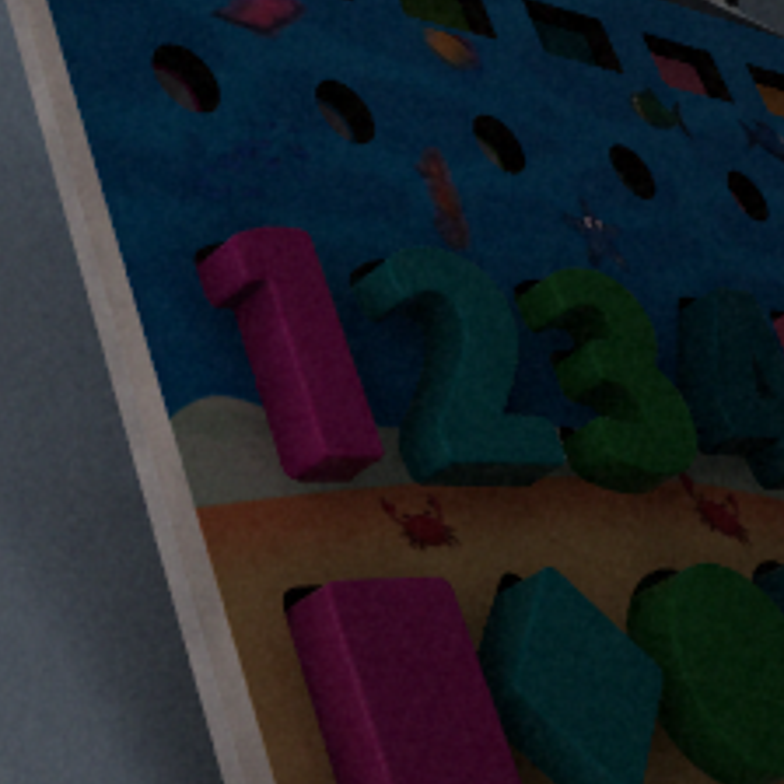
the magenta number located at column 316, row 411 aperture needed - 0.014 m
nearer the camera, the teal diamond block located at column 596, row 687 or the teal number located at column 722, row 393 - the teal diamond block
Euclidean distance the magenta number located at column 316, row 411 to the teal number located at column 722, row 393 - 0.096 m
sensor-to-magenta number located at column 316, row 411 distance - 0.226 m
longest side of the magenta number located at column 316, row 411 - 0.036 m
